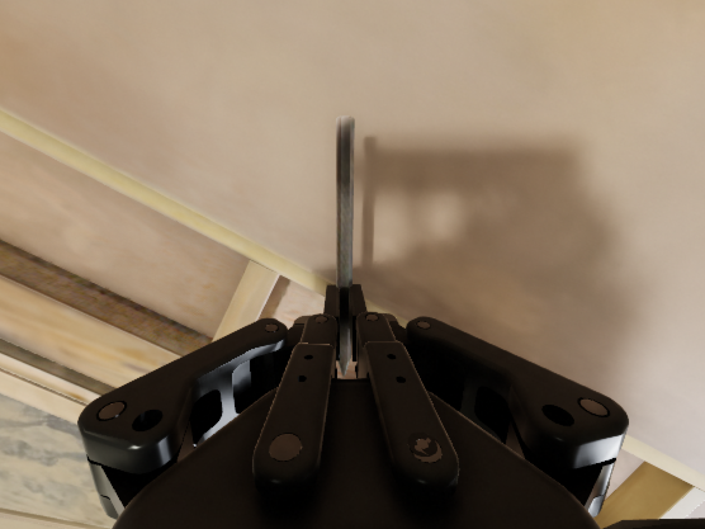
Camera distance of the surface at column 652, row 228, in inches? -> approx. 7.9 inches
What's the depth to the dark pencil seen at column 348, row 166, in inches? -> approx. 5.1 inches
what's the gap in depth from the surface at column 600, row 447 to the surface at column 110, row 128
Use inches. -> approx. 3.8 inches
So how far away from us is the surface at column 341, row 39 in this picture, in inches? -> approx. 6.1 inches
